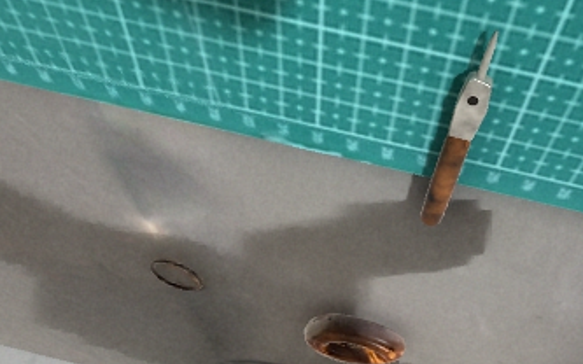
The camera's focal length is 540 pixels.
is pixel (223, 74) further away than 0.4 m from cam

No.

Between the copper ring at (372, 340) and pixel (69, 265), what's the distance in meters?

0.152

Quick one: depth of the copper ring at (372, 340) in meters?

0.221

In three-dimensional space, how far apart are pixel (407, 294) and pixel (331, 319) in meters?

0.038

